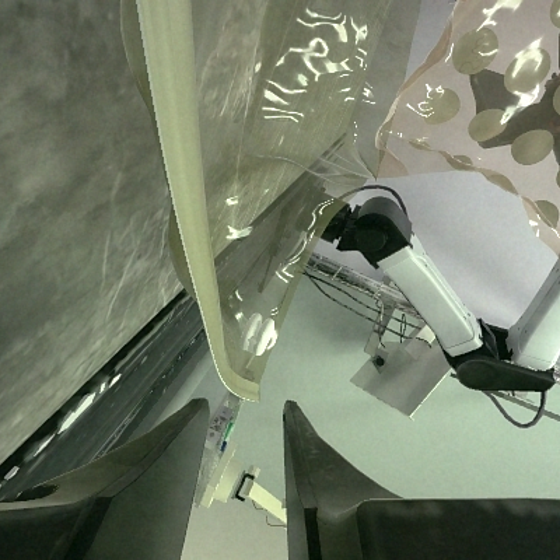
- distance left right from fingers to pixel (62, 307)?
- It comes to 6.9 centimeters left.
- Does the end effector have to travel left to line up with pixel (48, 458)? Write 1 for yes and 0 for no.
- 1
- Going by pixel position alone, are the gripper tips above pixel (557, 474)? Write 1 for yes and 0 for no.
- 1.
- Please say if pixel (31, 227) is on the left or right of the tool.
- Left, I think.
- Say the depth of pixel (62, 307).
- Somewhere near 13.5 centimeters.
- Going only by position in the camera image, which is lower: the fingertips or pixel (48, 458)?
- Pixel (48, 458) is lower in the camera image.
